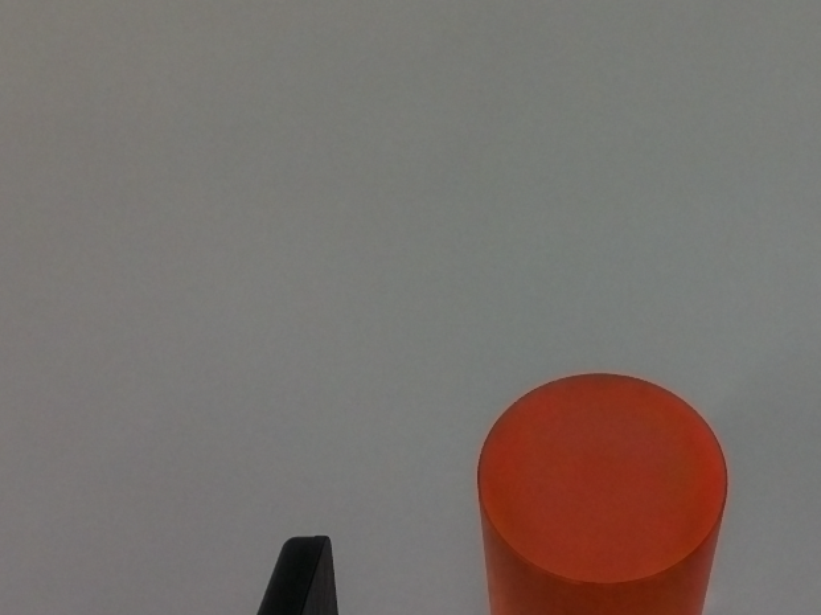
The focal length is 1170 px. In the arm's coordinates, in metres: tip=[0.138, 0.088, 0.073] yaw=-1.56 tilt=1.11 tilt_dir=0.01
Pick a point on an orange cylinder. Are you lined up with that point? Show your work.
Orange cylinder: pixel (612, 597)
Spot straight below the gripper: (618, 578)
Offset right in the picture ~ -0.001 m
Offset up in the picture ~ -0.001 m
Picture right, in the arm's axes = (cos(yaw), sin(yaw)) = (cos(-1.56), sin(-1.56)) = (0.011, -1.000)
Picture up, in the arm's axes = (-sin(yaw), cos(yaw)) = (1.000, 0.011)
Move = offset right * picture right + offset up * picture up = -0.001 * (0.011, -1.000) + (-0.001) * (1.000, 0.011) = (-0.001, 0.001) m
Target = tip + move = (0.138, 0.088) + (-0.001, 0.001) = (0.137, 0.089) m
Length of the move = sqrt((-0.001)**2 + 0.001**2) = 0.001 m
Lined up (within 0.02 m)? 0.001 < 0.02, so yes
